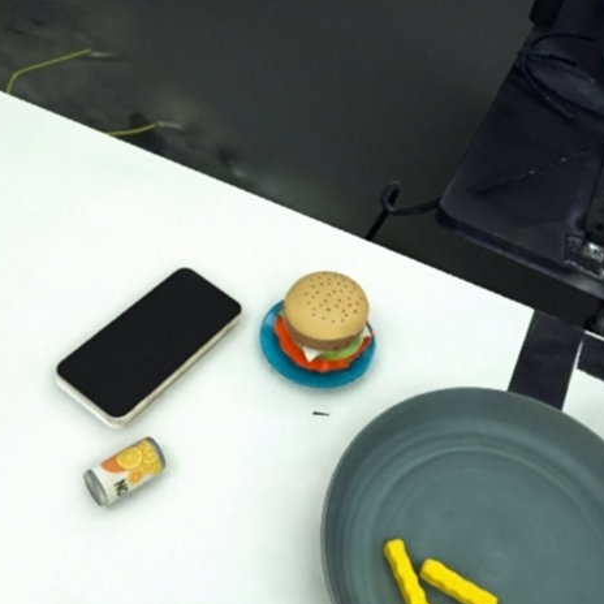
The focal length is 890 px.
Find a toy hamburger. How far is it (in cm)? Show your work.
Location: (339, 316)
Opposite edges: (289, 356), (360, 285)
Size in pixels = √((360 - 289)² + (356 - 285)²) = 100 px
True size ≈ 8.2 cm
Depth = focal length · true size / size in pixels = 890 · 8.2 / 100 = 73.0 cm
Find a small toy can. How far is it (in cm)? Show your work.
Location: (106, 480)
Opposite edges: (89, 491), (161, 449)
Size in pixels = √((161 - 89)² + (491 - 449)²) = 83 px
True size ≈ 5.6 cm
Depth = focal length · true size / size in pixels = 890 · 5.6 / 83 = 60.0 cm
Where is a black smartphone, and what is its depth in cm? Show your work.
Location: (190, 320)
Opposite edges: (82, 403), (213, 285)
Size in pixels = √((213 - 82)² + (403 - 285)²) = 176 px
True size ≈ 14.9 cm
Depth = focal length · true size / size in pixels = 890 · 14.9 / 176 = 75.3 cm
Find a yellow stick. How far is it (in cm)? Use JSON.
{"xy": [464, 590], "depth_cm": 58.4}
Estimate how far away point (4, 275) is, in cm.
74.7
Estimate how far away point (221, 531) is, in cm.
63.1
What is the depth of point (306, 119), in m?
2.118
